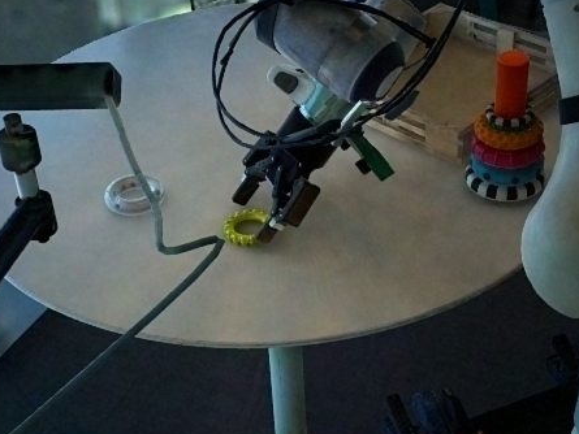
<question>I need the actual distance from the magenta ring at (492, 159) to the orange stacking post at (505, 102), not the on-screen one. Tell me briefly.</question>
<answer>Best guess: 0.08 meters.</answer>
<question>Guess how far the orange stacking post at (505, 102) is from the lens. Tell me briefly.</question>
<answer>It's about 1.46 meters away.</answer>
<question>So is the surface at (112, 350) further from the camera than 0.4 meters, would you say? True or false?</question>
<answer>true</answer>
<question>Any idea how far the surface at (85, 151) is from the clear ring at (132, 209)? Tell me briefly.</question>
<answer>Straight line: 0.20 meters.</answer>
<question>Can you measure the surface at (207, 94) to the lime green bumpy ring at (237, 218)? Tell me briefly.</question>
<answer>Approximately 0.36 meters.</answer>
<question>How far off is the magenta ring at (492, 159) from whoever took this picture? Tell me briefly.</question>
<answer>1.48 meters, roughly.</answer>
<question>Find the depth of the clear ring at (132, 209). Tell me briefly.</question>
<answer>Maybe 1.52 meters.</answer>
<question>At what distance from the camera does the lime green bumpy ring at (237, 218) appear? Tell me briefly.</question>
<answer>Somewhere near 1.50 meters.</answer>
